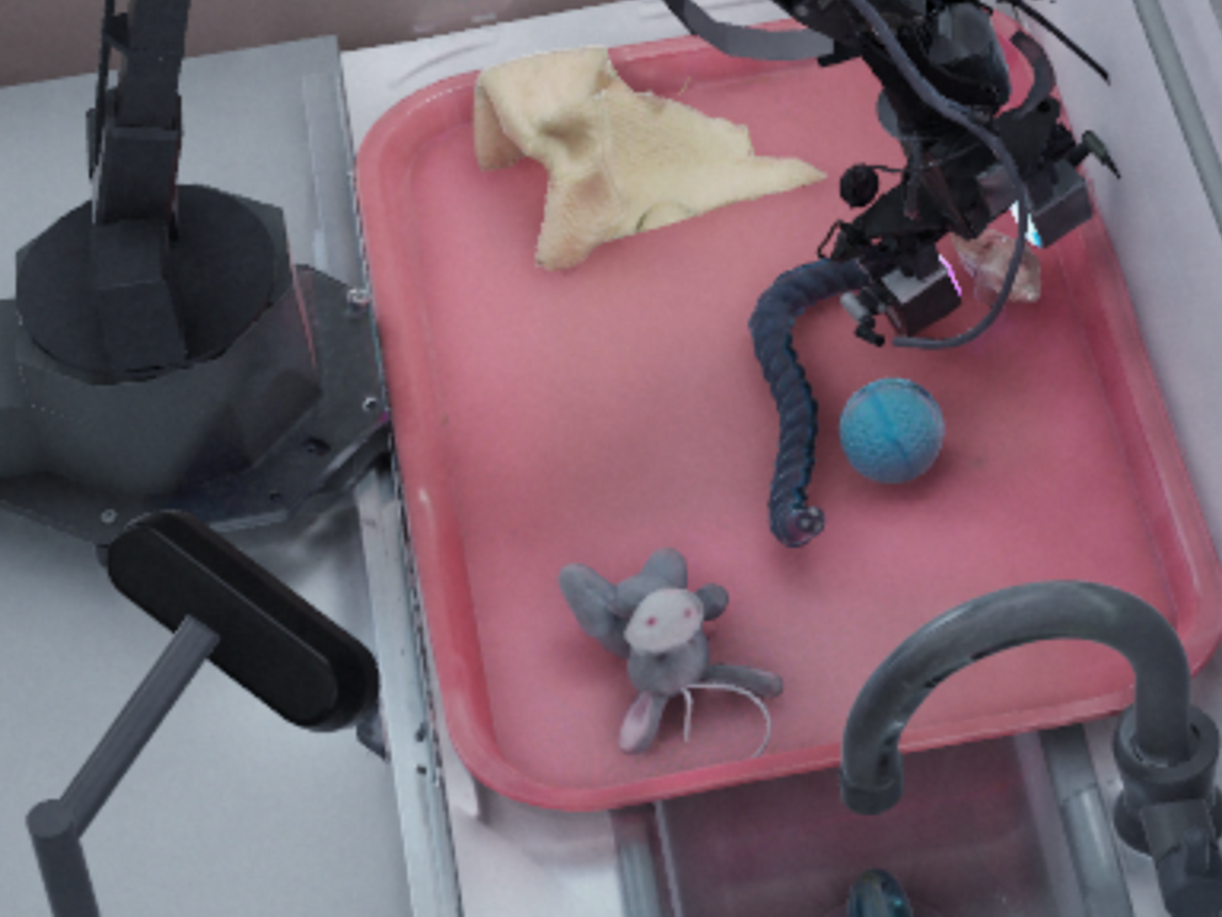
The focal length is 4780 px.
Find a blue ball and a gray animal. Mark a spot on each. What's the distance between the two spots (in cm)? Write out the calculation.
Blue ball: at (902, 444), depth ≈ 186.4 cm
Gray animal: at (650, 619), depth ≈ 179.1 cm
Difference in the image plane ≈ 11.3 cm
Depth difference = 186.4 - 179.1 = 7.3 cm
Straight-line distance = √(difference in the image plane² + depth difference²) = √(11.3² + 7.3²) = 13.5 cm
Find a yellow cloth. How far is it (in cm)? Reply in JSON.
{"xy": [593, 125], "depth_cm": 200.8}
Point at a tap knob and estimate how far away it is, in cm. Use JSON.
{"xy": [1188, 886], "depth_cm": 170.8}
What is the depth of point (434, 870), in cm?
176.0
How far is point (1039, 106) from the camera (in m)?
1.904
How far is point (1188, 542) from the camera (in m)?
1.839
